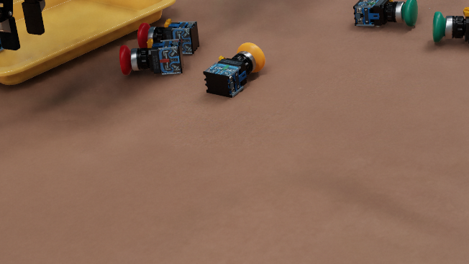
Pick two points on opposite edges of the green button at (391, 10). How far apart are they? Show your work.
True size ≈ 8.2 cm
Edge pixels: (354, 10), (417, 11)
Size in the image = √((417 - 354)² + (11 - 10)²) = 63 px
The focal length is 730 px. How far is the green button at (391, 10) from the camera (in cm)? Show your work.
Depth = focal length × true size / size in the image = 730 × 8.2 / 63 = 95.0 cm
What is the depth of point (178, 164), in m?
0.728
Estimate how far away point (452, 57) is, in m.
0.875
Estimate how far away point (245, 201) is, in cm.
65.6
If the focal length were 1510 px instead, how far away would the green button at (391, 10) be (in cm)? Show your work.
Depth = focal length × true size / size in the image = 1510 × 8.2 / 63 = 196.5 cm
